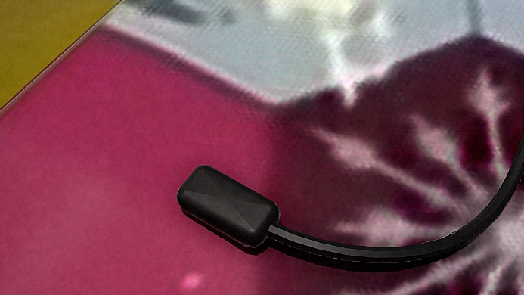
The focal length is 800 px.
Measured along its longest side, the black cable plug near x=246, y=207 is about 1.9 cm.
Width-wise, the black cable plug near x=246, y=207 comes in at 1.0 cm.
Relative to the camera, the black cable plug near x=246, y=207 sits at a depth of 14.9 cm.
